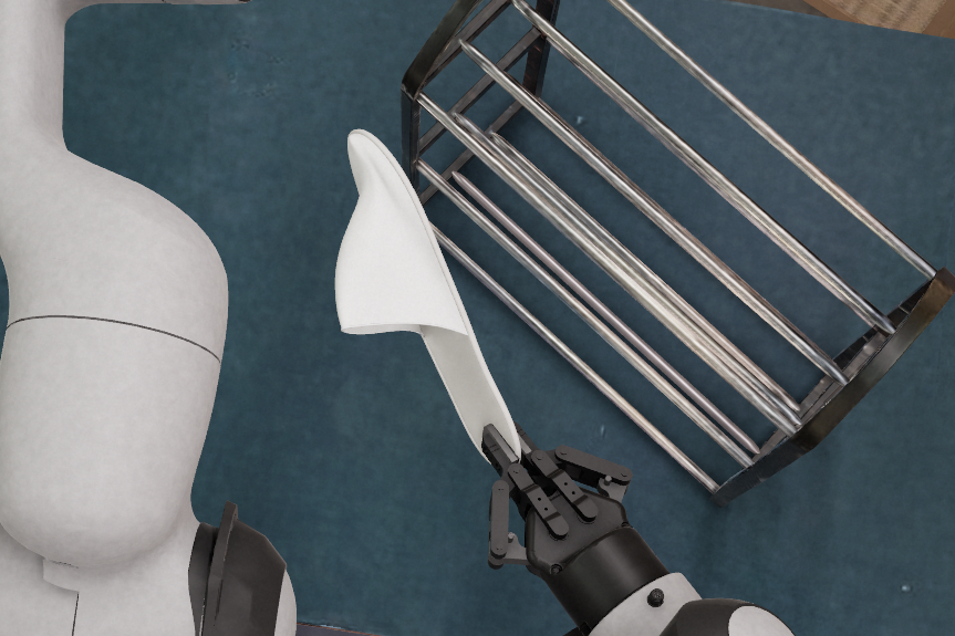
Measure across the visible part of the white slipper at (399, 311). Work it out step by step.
Actual size ≈ 8.3 cm
Edges: (348, 333), (455, 288)
Size in the image = √((455 - 348)² + (333 - 288)²) = 116 px
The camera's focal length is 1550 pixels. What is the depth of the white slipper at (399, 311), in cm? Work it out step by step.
Distance = focal length · actual size / size in the image = 1550 · 8.3 / 116 = 110.9 cm
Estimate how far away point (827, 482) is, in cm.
152.4
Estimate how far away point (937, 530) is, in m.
1.517
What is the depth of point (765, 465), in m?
1.290
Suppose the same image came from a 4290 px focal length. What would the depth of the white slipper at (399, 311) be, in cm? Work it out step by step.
Distance = focal length · actual size / size in the image = 4290 · 8.3 / 116 = 307.0 cm
